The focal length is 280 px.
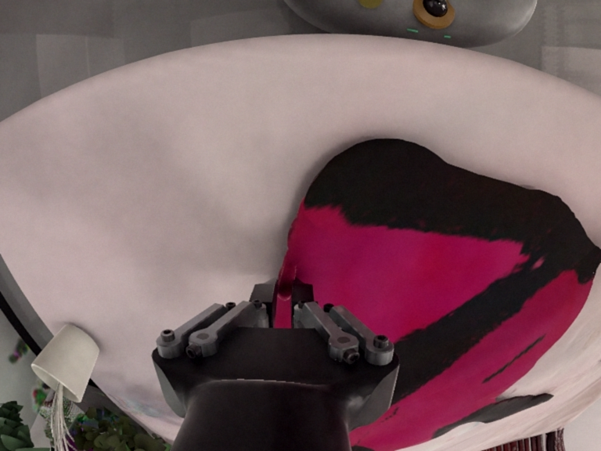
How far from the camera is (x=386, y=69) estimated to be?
0.14 m

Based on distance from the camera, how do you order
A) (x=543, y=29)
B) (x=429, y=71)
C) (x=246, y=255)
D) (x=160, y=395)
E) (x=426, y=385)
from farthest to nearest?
(x=543, y=29) > (x=160, y=395) > (x=426, y=385) > (x=246, y=255) > (x=429, y=71)

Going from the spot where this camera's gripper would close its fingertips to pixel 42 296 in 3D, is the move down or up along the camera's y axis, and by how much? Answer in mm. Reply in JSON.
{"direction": "down", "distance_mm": 57}

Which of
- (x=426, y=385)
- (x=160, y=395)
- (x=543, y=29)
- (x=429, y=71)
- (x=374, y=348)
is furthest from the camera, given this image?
(x=543, y=29)

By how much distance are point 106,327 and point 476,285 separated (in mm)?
414

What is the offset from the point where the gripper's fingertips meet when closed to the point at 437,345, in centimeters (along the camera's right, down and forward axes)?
(15.9, 8.9, 5.1)

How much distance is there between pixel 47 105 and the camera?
5.82 inches

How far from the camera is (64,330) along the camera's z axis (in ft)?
0.87

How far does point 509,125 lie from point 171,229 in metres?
0.27

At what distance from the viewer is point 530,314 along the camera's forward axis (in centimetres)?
24.0

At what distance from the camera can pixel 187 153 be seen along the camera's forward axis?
0.563 feet

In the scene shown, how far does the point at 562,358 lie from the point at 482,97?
617 millimetres

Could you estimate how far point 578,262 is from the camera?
0.20m

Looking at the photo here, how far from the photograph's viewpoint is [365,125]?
16.3 cm

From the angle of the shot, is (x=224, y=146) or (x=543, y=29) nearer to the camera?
(x=224, y=146)

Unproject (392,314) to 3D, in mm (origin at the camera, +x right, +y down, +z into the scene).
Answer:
(82, 79, 232)

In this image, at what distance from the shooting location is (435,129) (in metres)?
0.16

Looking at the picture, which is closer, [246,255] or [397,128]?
[397,128]

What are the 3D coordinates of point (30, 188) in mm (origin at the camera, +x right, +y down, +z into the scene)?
(-266, -37, 182)

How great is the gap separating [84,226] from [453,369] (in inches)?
17.51

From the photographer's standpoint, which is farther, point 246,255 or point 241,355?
point 246,255

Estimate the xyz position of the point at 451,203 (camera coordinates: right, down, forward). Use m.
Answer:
(0.102, -0.015, 0.169)

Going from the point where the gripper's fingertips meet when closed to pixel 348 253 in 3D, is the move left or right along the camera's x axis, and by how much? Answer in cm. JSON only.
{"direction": "right", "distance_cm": 4.4}

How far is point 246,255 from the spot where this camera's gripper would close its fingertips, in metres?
0.04

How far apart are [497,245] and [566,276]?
156mm

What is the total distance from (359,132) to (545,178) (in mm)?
178

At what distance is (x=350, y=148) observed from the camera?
15.7cm
